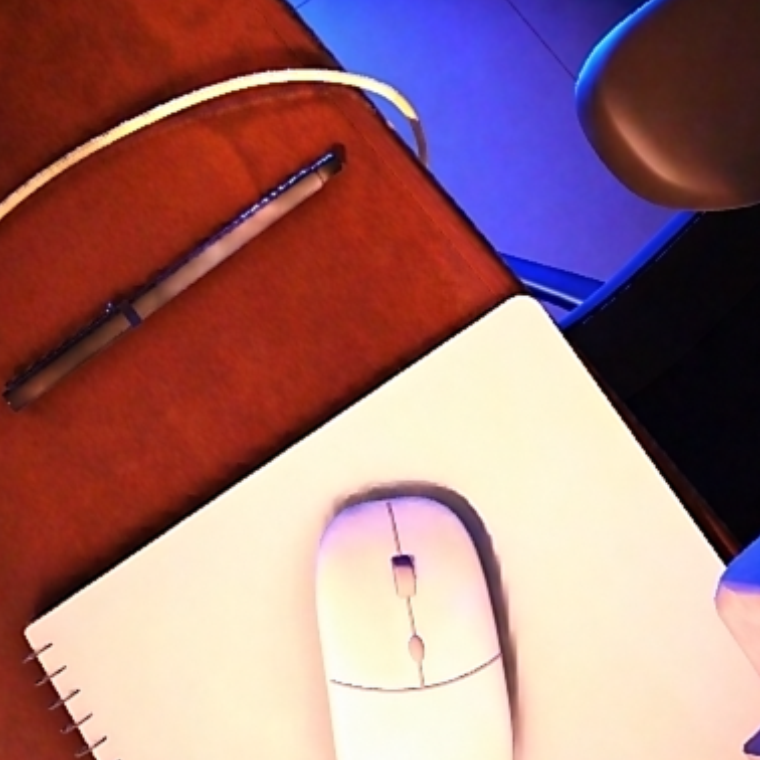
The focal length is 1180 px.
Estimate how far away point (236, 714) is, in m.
0.389
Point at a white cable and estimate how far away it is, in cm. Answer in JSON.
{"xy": [63, 161], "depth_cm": 42.8}
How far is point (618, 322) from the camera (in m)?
0.734
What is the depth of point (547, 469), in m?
0.419
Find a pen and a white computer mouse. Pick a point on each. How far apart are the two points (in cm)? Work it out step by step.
Pen: pixel (35, 381), depth ≈ 41.0 cm
White computer mouse: pixel (437, 668), depth ≈ 38.0 cm
Difference in the image plane ≈ 16.1 cm
Depth difference = 41.0 - 38.0 = 3.0 cm
Total distance = sqrt(difference in the image plane^2 + depth difference^2) = sqrt(16.1^2 + 3.0^2) = 16.4 cm
